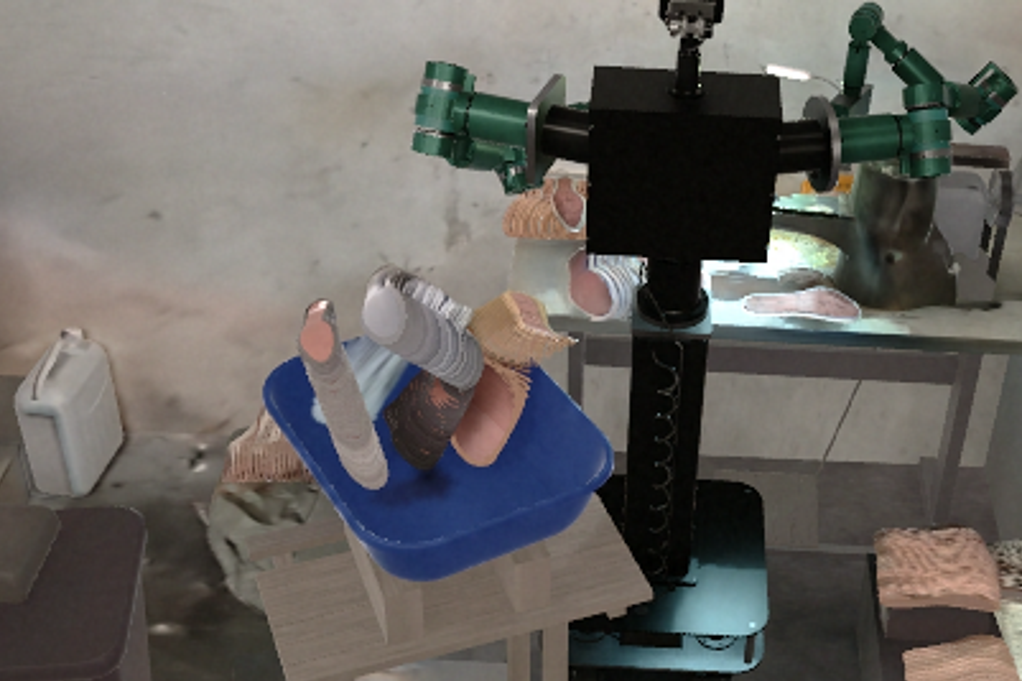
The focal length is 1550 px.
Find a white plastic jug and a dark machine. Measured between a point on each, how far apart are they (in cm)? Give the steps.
White plastic jug: at (64, 383), depth ≈ 372.8 cm
Dark machine: at (913, 246), depth ≈ 320.2 cm
Offset across the image ≈ 197.4 cm
Depth offset = 372.8 - 320.2 = 52.6 cm
Distance = √(offset across the image² + depth offset²) = √(197.4² + 52.6²) = 204.3 cm
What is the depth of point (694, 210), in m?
2.65
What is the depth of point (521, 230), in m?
3.40
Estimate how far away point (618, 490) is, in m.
3.42
